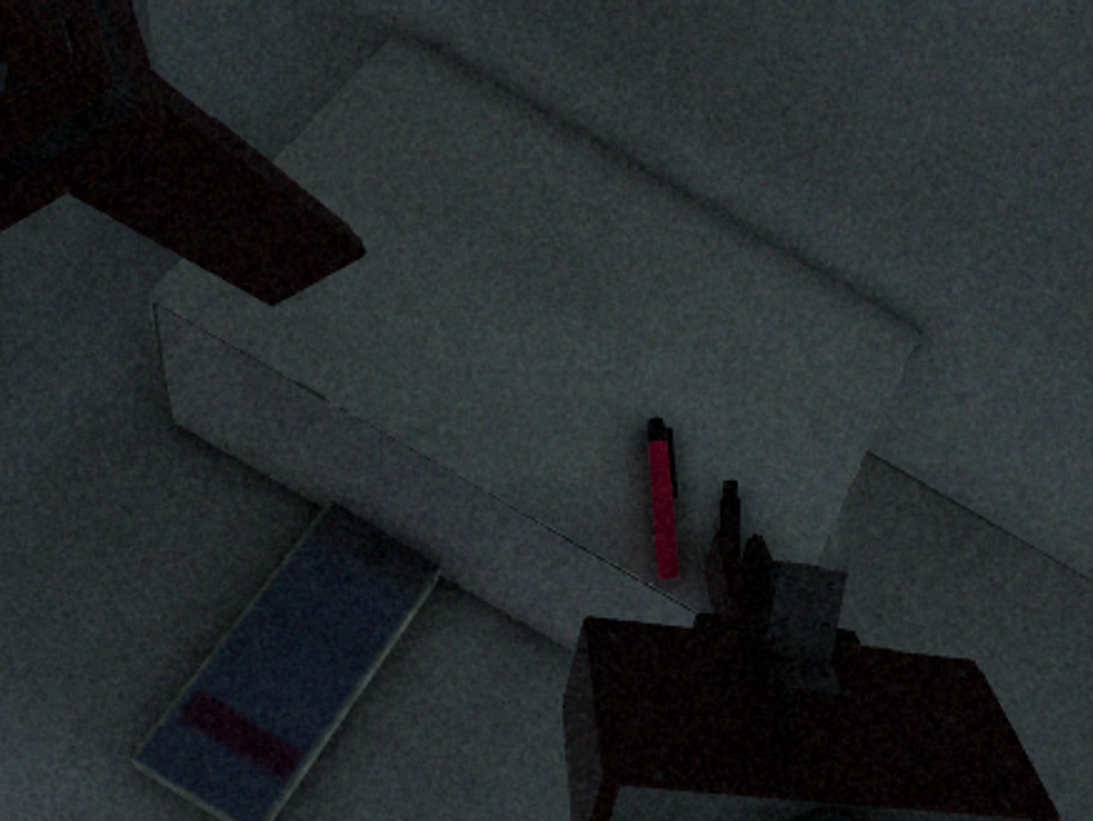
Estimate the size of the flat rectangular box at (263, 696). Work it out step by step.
Physical size ≈ 15.7 cm
Opposite edges: (192, 801), (379, 529)
Size in pixels = sqrt((379 - 192)^2 + (801 - 529)^2) = 330 px
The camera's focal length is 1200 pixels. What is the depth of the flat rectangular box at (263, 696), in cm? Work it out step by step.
Depth = focal length * physical size / size in pixels = 1200 * 15.7 / 330 = 57.1 cm
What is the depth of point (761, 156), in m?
0.61
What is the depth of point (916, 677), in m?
0.46
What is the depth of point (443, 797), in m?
0.60
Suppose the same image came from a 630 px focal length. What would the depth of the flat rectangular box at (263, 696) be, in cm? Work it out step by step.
Depth = focal length * physical size / size in pixels = 630 * 15.7 / 330 = 30.0 cm
